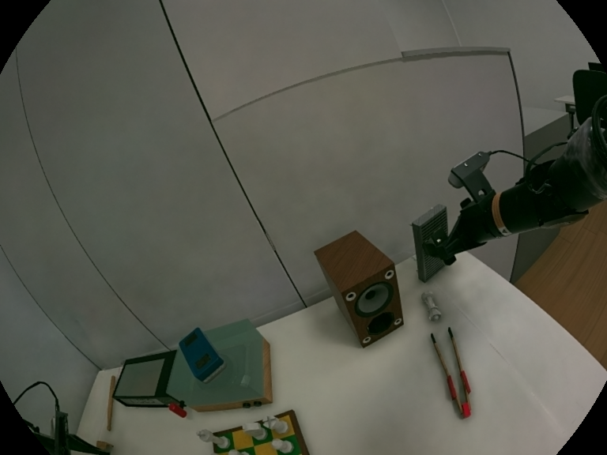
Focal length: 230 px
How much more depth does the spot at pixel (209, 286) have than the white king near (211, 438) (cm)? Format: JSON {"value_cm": 22.9}
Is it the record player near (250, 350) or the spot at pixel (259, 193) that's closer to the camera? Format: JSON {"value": "record player near (250, 350)"}
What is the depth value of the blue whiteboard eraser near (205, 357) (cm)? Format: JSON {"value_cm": 31.0}
